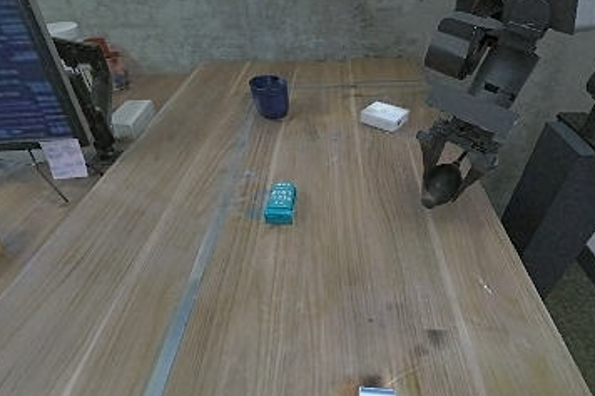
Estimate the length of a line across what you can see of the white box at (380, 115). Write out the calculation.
Real size ≈ 10.6 cm
Endpoints: (361, 111), (405, 122)
Size in the image = √((405 - 361)² + (122 - 111)²) = 45 px
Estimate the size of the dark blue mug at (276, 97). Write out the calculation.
Real size ≈ 8.7 cm
Endpoints: (252, 97), (289, 97)
Size in the image = 289 - 252 = 37 px
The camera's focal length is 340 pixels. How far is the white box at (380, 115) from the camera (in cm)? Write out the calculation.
Depth = focal length · real size / size in the image = 340 · 10.6 / 45 = 80.1 cm
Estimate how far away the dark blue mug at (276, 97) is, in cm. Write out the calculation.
Depth = focal length · real size / size in the image = 340 · 8.7 / 37 = 79.9 cm
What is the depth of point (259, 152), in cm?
72.5
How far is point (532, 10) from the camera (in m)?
0.336
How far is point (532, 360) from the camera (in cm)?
38.1
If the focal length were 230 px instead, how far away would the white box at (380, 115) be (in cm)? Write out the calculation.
Depth = focal length · real size / size in the image = 230 · 10.6 / 45 = 54.2 cm
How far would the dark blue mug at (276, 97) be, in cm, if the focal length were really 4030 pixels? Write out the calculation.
Depth = focal length · real size / size in the image = 4030 · 8.7 / 37 = 947.6 cm
